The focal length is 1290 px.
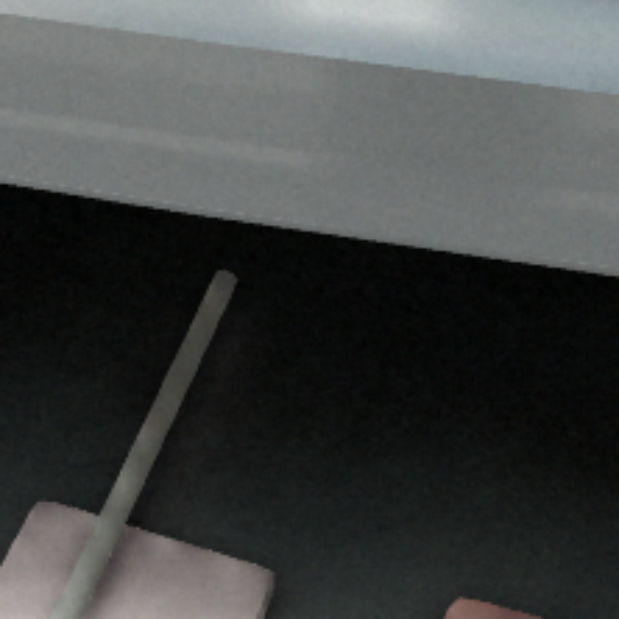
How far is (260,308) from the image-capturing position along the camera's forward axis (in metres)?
0.725

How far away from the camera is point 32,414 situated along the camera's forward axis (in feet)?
2.243

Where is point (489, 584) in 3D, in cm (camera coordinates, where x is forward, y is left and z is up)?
(58.8, -8.3, -12.8)

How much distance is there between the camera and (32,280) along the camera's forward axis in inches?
29.67

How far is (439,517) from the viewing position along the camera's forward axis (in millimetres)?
617

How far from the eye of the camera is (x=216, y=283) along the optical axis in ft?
2.321

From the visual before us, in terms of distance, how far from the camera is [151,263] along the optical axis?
2.480 feet

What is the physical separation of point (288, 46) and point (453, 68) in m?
0.018

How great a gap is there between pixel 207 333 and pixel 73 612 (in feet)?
0.570

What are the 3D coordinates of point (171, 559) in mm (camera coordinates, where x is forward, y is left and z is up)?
(600, 64, -116)

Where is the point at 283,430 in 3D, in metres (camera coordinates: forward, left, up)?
(0.662, 0.013, -0.062)

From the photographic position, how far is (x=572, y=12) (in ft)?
0.433

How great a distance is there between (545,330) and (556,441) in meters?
0.077

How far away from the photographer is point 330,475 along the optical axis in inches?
25.20

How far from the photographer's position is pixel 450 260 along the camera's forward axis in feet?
2.427
